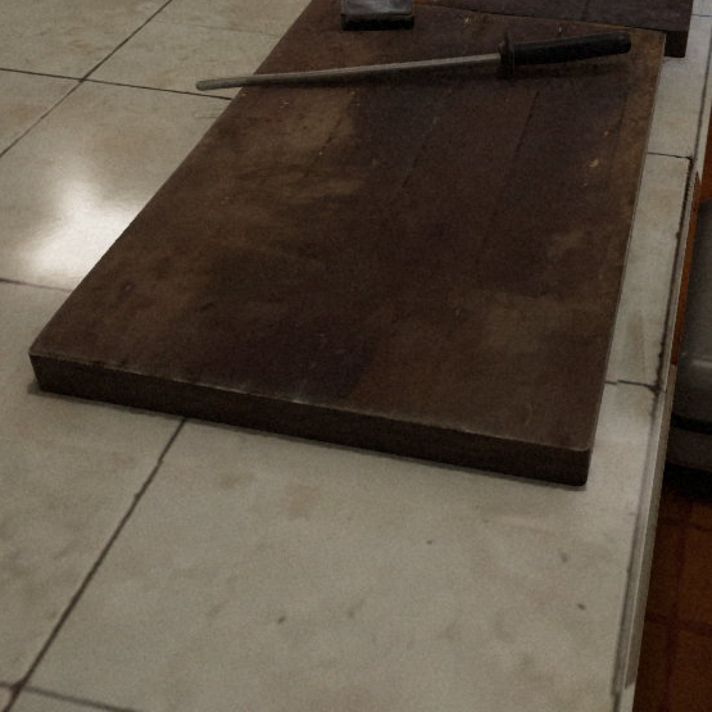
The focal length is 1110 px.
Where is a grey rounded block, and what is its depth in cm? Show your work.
Location: (358, 10)
Edge pixels: (339, 12), (414, 12)
Size in pixels = 414 - 339 = 75 px
Actual size ≈ 7.9 cm
Depth = focal length × actual size / size in pixels = 1110 × 7.9 / 75 = 116.9 cm
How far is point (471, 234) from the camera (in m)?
0.898
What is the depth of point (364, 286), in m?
0.840
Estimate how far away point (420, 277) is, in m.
0.850
